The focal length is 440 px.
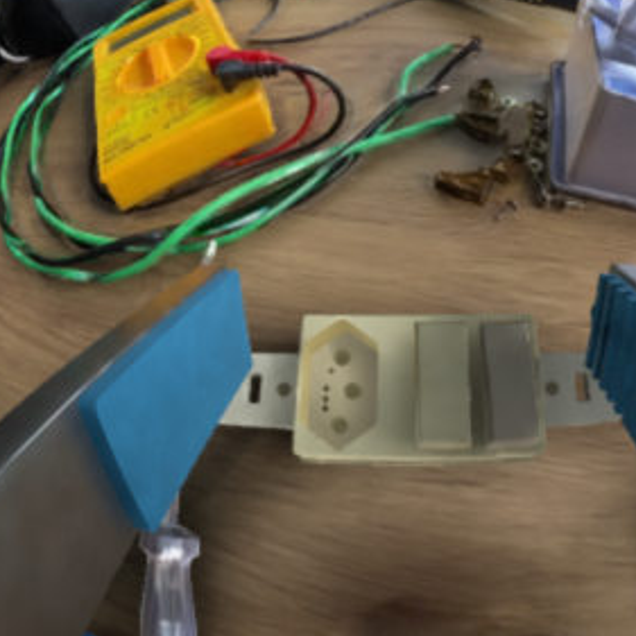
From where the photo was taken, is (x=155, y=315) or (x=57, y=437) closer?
(x=57, y=437)

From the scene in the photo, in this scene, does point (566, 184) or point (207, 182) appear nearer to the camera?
point (566, 184)

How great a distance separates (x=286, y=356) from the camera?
0.114 meters

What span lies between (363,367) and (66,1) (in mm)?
311

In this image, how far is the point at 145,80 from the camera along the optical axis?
0.575 ft

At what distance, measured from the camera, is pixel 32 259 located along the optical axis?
0.541 feet

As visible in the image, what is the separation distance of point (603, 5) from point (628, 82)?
43mm

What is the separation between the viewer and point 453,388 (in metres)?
0.089

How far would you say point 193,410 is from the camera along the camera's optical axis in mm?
67

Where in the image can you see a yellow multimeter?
(166,112)

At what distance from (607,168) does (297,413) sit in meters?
0.124

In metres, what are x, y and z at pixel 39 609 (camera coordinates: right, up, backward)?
(-0.030, -0.030, -0.033)

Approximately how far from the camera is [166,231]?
5.99 inches

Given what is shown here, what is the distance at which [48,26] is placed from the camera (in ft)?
0.740

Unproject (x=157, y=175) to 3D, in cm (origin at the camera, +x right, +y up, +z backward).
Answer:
(-6.3, 5.2, -15.6)

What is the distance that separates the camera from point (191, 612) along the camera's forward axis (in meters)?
0.104

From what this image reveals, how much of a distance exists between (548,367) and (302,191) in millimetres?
99
